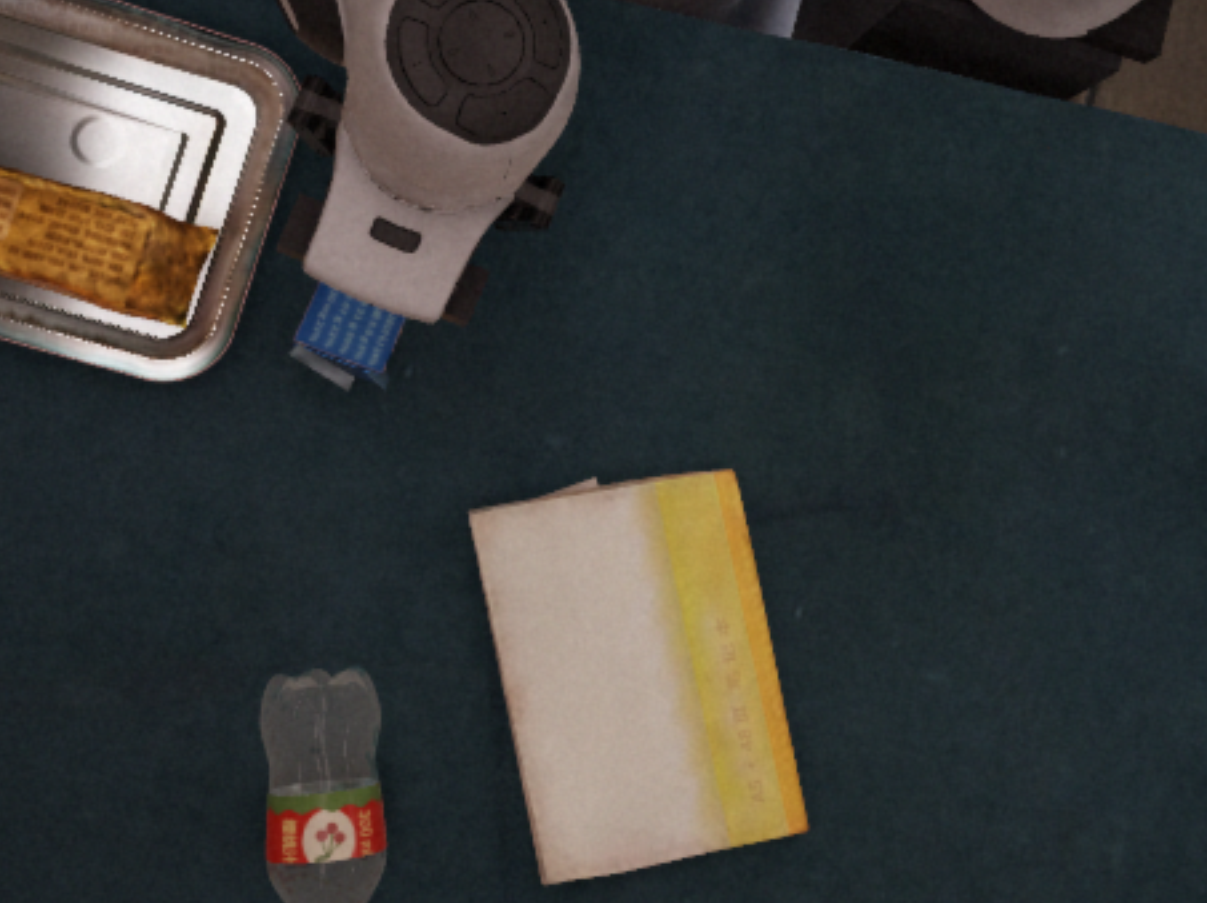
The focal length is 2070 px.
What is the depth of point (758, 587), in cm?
115.2
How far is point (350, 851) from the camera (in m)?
1.029
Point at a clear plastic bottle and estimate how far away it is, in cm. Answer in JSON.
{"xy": [305, 792], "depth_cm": 102.8}
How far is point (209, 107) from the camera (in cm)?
110.9
